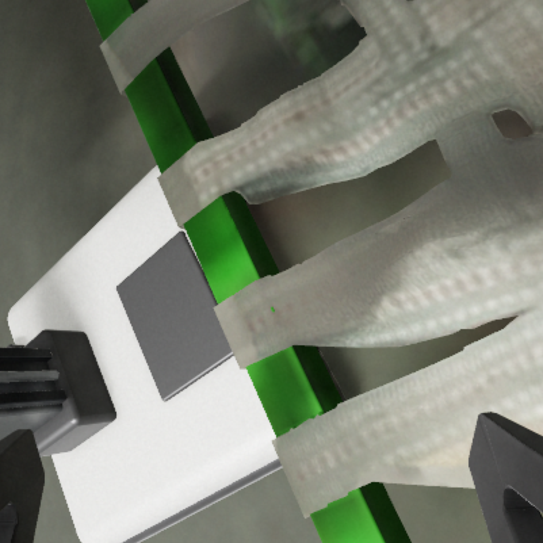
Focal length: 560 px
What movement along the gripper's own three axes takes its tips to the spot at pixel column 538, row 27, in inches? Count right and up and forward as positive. +5.8, +2.6, +8.9
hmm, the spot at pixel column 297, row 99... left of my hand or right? right
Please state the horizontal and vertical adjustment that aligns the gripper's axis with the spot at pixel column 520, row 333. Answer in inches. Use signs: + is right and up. +5.2, -2.3
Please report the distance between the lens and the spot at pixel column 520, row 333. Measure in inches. 10.4
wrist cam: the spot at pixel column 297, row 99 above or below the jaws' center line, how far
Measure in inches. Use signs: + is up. +1.1
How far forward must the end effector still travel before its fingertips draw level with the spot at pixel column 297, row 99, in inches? 10.1
